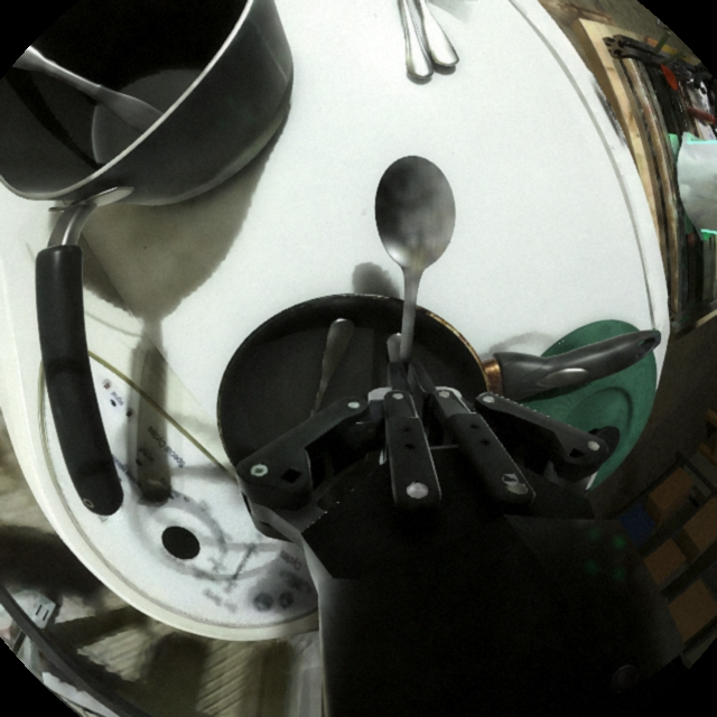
<question>Distance from camera to the large spoon seen at x=408, y=238: does it exceed 0.2 metres?</question>
<answer>no</answer>
<question>Distance from camera to pixel x=579, y=326: does it exceed 0.1 metres?</question>
<answer>yes</answer>
<question>Distance from camera to the silver utensil seen at x=433, y=37: does it exceed 0.1 metres?</question>
<answer>yes</answer>
<question>Distance from camera to pixel x=303, y=189: does it exceed 0.3 metres?</question>
<answer>no</answer>
<question>Distance from camera to pixel x=357, y=38: does it exceed 0.07 metres?</question>
<answer>yes</answer>
